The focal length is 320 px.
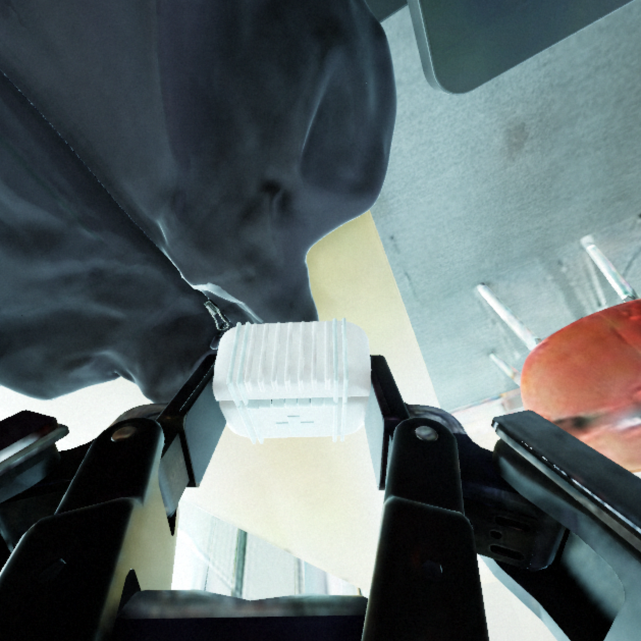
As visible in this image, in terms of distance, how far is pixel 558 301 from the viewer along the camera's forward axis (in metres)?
1.247

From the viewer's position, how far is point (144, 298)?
0.246 metres

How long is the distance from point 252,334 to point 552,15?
0.217 meters

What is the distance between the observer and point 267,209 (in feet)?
0.670

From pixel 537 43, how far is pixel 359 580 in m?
1.258

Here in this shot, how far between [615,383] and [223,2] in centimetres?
105.1

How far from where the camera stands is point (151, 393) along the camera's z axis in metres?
0.277

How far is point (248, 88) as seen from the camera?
0.180m

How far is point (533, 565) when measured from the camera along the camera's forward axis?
5.8 cm

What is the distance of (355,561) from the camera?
33.28 inches

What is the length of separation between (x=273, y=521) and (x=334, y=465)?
240 mm

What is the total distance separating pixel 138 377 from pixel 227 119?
0.703 ft

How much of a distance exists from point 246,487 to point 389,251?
0.813 metres

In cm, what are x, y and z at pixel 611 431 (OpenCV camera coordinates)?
(68.0, 25.9, 73.1)

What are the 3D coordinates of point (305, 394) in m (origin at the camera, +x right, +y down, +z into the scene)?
(-0.004, 0.022, 0.091)

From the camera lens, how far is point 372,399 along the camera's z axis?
0.087 m

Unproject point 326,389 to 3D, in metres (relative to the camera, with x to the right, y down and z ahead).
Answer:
(0.002, 0.019, 0.088)

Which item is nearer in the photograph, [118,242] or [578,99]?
[118,242]

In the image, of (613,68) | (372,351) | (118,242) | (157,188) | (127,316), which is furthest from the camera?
(613,68)

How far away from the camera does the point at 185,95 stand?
0.581 feet

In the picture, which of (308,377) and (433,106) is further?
(433,106)

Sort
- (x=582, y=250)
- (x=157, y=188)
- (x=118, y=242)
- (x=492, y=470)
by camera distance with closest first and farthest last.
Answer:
1. (x=492, y=470)
2. (x=157, y=188)
3. (x=118, y=242)
4. (x=582, y=250)
